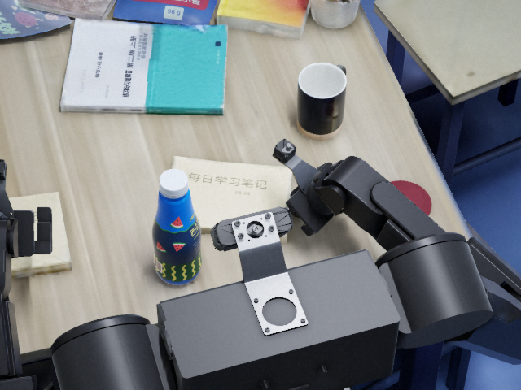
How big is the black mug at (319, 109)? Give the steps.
Real span ≈ 12.8 cm
Opposite edges: (318, 140), (323, 62)
Span in the image = sqrt((323 - 318)^2 + (140 - 62)^2) = 78 px
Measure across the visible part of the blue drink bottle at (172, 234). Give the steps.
Real span ≈ 7.1 cm
Opposite edges: (152, 235), (200, 234)
Span in the image = sqrt((200 - 152)^2 + (235 - 234)^2) = 48 px
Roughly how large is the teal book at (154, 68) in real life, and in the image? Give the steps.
Real span ≈ 26.7 cm
Opposite edges: (67, 65), (225, 72)
Span in the image = sqrt((225 - 67)^2 + (72 - 65)^2) = 158 px
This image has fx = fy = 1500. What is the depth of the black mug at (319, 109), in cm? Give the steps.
Depth = focal length * real span / span in the image = 1500 * 12.8 / 78 = 246.2 cm
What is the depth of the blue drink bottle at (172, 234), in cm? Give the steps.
Depth = focal length * real span / span in the image = 1500 * 7.1 / 48 = 221.9 cm
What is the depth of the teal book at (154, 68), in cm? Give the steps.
Depth = focal length * real span / span in the image = 1500 * 26.7 / 158 = 253.5 cm
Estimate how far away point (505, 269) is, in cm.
210.5
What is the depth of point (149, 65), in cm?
254.2
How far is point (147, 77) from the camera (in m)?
2.524
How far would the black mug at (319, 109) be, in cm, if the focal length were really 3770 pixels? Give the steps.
Depth = focal length * real span / span in the image = 3770 * 12.8 / 78 = 618.7 cm
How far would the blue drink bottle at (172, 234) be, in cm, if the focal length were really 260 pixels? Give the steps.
Depth = focal length * real span / span in the image = 260 * 7.1 / 48 = 38.5 cm
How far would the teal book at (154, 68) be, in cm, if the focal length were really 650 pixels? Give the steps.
Depth = focal length * real span / span in the image = 650 * 26.7 / 158 = 109.8 cm
